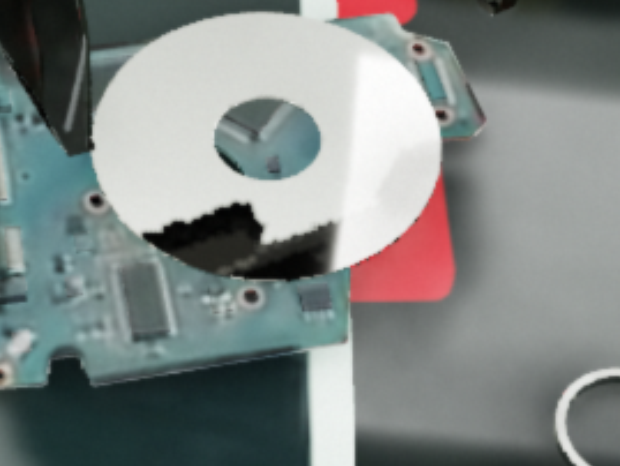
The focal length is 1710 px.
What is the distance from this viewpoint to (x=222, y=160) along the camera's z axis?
0.319 meters

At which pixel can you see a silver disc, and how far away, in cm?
(222, 63), 32.9 cm

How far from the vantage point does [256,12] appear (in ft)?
1.107

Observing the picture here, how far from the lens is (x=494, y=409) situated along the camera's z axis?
0.948 feet

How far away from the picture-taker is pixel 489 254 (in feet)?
1.014

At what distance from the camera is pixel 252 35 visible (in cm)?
33.3

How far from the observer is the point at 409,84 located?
32.8cm

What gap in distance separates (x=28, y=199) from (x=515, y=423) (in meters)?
0.095

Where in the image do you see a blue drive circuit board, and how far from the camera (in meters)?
[33,289], 0.296 meters

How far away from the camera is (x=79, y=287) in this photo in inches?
11.66

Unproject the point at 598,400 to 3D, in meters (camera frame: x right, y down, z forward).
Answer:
(0.049, 0.029, 0.291)

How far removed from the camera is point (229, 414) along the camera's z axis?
0.286 metres

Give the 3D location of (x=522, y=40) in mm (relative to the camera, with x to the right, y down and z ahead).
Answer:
(42, -39, 342)
